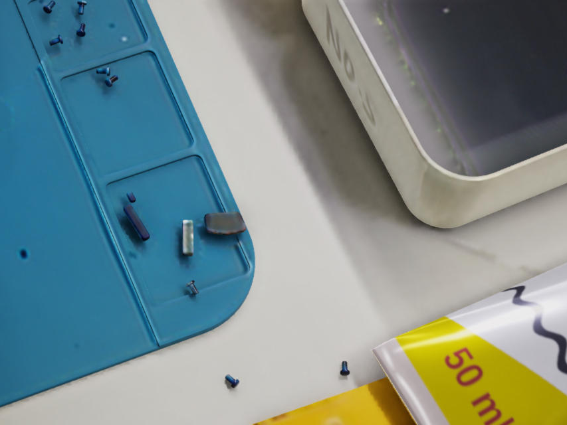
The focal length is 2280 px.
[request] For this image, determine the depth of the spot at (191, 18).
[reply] Approx. 23.9 inches
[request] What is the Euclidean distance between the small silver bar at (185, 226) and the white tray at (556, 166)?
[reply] Approx. 3.7 inches
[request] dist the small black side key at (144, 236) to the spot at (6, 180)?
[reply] Approx. 1.5 inches
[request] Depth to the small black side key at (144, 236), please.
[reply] Approx. 22.6 inches
